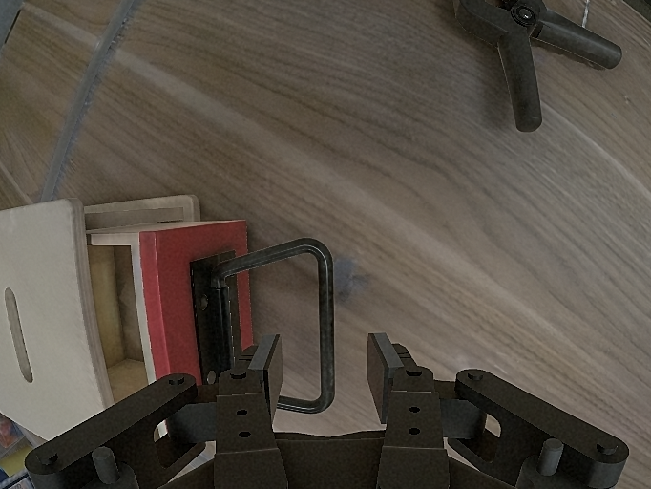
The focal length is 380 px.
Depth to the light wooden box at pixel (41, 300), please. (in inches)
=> 6.1 in
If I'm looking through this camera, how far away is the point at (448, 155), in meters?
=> 0.206 m
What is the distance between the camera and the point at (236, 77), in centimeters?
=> 23.3 cm
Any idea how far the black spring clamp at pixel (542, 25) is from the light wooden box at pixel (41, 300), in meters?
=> 0.306 m
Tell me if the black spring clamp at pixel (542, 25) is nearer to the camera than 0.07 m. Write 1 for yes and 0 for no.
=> 0
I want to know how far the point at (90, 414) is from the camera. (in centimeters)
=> 15.7 cm
